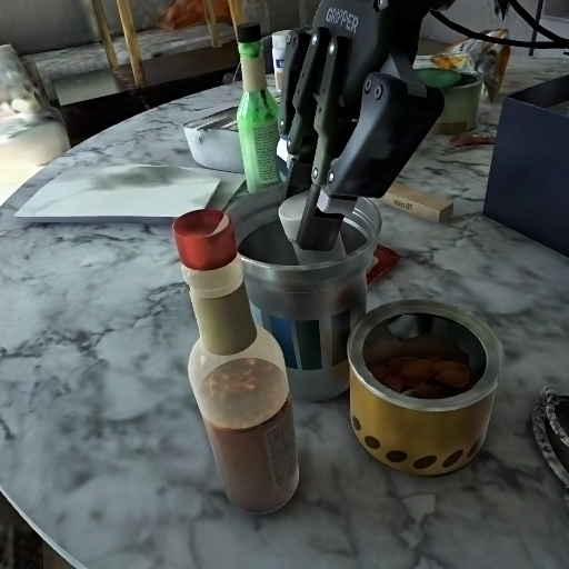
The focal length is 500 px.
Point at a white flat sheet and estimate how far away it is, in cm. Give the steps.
Location: (135, 185)
Edges: (37, 191), (233, 194)
Size in pixels = sqrt((233 - 37)^2 + (194 - 191)^2) = 196 px
Physical size ≈ 25.2 cm
Depth = focal length * physical size / size in pixels = 500 * 25.2 / 196 = 64.3 cm
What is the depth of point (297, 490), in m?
0.287
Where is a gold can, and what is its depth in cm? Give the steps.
Location: (421, 385)
Edges: (425, 299), (425, 477)
Size in pixels = 477 - 299 = 178 px
Physical size ≈ 10.5 cm
Depth = focal length * physical size / size in pixels = 500 * 10.5 / 178 = 29.5 cm
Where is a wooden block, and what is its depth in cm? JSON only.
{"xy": [395, 195], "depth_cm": 52.4}
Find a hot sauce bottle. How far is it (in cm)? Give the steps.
Location: (253, 463)
Edges: (194, 395), (286, 375)
Size in pixels = sqrt((286 - 194)^2 + (395 - 375)^2) = 94 px
Physical size ≈ 4.3 cm
Depth = focal length * physical size / size in pixels = 500 * 4.3 / 94 = 22.9 cm
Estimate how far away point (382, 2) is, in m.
0.201
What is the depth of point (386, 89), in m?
0.190
